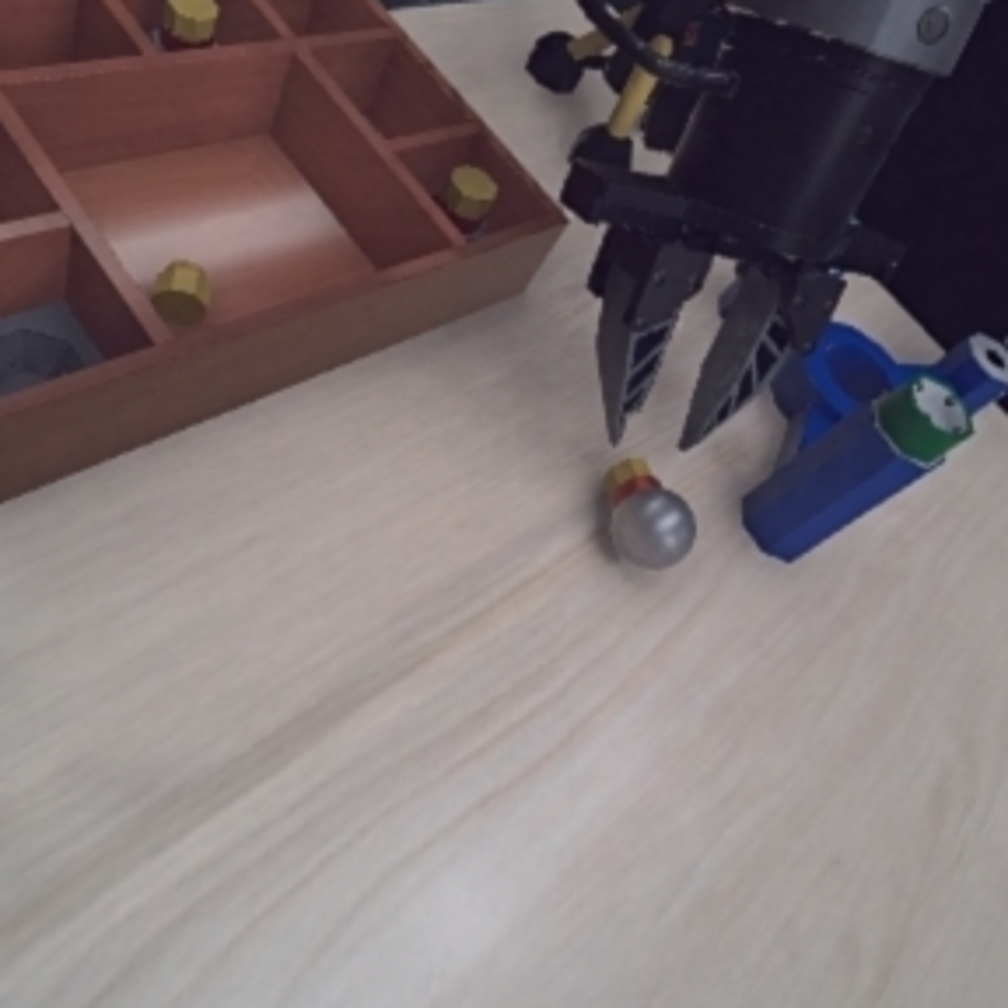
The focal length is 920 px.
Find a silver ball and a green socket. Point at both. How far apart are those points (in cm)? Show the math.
Silver ball: at (659, 537), depth ≈ 35.5 cm
Green socket: at (925, 428), depth ≈ 34.3 cm
Gap in the image plane ≈ 10.6 cm
Depth gap = 35.5 − 34.3 = 1.2 cm
Straight-line distance = √(gap in the image plane² + depth gap²) = √(10.6² + 1.2²) = 10.7 cm
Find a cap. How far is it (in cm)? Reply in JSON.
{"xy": [190, 292], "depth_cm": 33.9}
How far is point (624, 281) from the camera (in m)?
0.34
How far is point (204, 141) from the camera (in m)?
0.41
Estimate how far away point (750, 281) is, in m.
0.36
